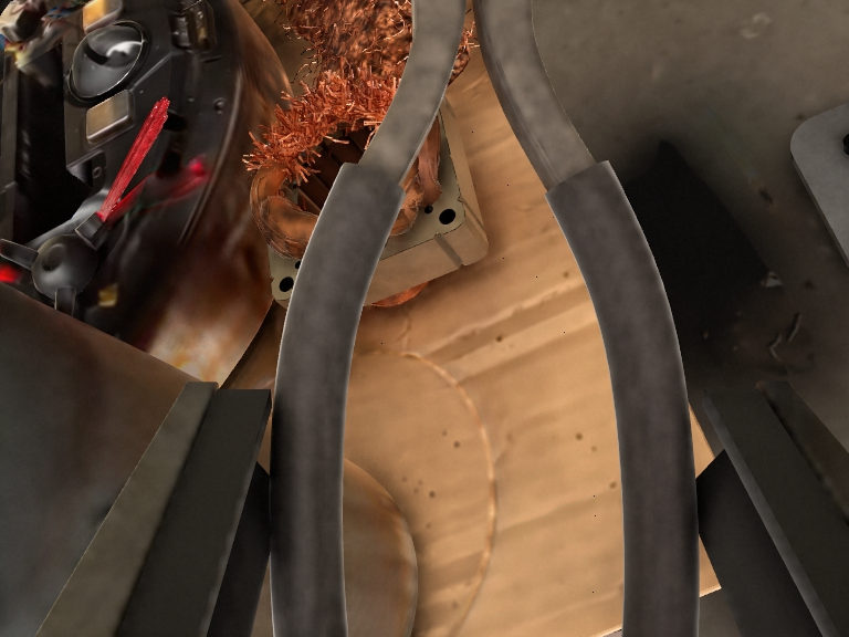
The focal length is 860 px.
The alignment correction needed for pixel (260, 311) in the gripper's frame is 7.4 centimeters to the left and 8.0 centimeters down.
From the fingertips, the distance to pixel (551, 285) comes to 18.1 centimeters.
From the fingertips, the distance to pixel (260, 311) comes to 22.7 centimeters.
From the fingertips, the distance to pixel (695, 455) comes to 15.1 centimeters.
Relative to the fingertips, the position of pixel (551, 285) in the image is higher.
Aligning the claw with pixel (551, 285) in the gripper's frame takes 3.6 centimeters to the right and 5.5 centimeters down.
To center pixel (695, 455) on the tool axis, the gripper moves 7.3 centimeters to the right and 8.1 centimeters down.
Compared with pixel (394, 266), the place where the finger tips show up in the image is lower.
